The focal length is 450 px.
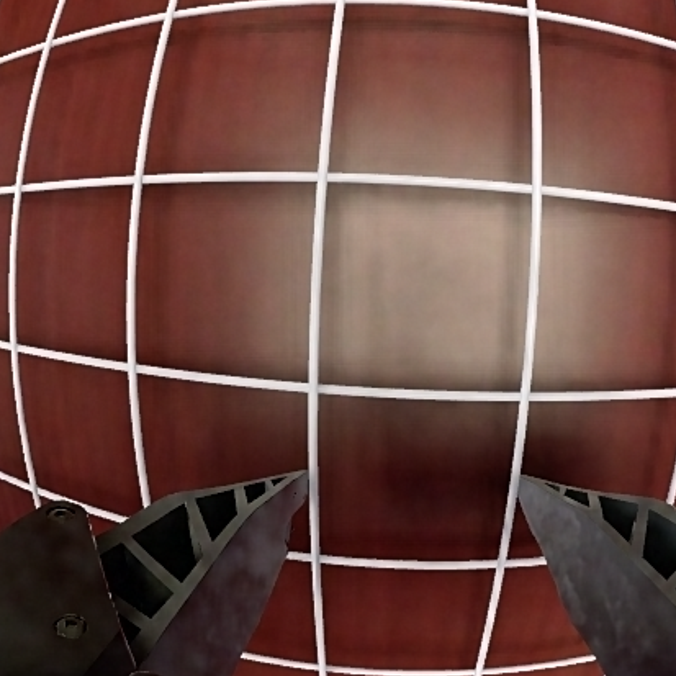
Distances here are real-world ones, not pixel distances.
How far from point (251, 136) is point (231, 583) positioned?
0.106 m

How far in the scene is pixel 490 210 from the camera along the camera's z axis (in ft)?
0.348

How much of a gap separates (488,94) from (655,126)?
52 mm

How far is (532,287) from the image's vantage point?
9.3 centimetres

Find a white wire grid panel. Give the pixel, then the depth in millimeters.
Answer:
[331, 77], 92 millimeters

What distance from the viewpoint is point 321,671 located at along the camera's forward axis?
0.118 m

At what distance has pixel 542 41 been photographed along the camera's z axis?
0.315 ft

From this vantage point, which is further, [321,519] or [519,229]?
[321,519]

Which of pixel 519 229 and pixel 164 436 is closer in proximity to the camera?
pixel 519 229

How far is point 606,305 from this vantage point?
10.5 centimetres

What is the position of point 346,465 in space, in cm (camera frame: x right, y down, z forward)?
(0.2, 3.6, 12.2)

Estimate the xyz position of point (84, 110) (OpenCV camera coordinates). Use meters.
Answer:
(-0.089, -0.072, 0.120)

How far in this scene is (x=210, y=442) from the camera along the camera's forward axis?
127 mm

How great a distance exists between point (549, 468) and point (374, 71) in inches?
4.81

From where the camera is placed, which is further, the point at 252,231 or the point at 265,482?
the point at 252,231

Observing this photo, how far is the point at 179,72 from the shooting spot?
0.113 m

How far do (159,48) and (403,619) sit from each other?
18.7 cm

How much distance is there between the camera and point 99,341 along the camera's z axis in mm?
129
